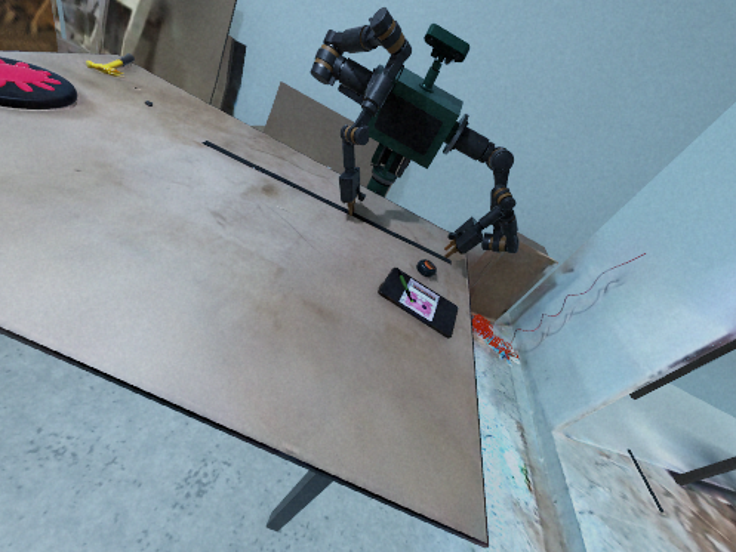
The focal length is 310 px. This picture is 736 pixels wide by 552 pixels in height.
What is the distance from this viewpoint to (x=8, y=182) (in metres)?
0.694

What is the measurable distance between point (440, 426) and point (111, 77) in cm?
167.2

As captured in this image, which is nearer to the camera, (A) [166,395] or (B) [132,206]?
(A) [166,395]

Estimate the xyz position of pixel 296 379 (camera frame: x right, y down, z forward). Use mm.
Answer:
(-144, 213, 640)

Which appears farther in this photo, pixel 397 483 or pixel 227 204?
pixel 227 204

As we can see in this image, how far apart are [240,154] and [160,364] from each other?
0.909 m

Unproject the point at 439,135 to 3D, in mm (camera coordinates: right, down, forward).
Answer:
(282, -551, 1221)

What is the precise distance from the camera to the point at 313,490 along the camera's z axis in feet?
2.548

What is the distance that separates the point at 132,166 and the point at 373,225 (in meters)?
0.780

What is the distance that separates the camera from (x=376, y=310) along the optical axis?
0.892m

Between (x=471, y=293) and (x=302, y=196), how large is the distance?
5.464 ft

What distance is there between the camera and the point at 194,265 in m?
0.740

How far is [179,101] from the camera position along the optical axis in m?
1.313

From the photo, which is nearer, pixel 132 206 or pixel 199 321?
pixel 199 321

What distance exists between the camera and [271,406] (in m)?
0.581

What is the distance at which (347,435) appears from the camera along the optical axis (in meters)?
0.599

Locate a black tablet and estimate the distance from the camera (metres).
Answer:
(437, 312), 0.974 metres

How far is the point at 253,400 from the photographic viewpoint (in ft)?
1.890
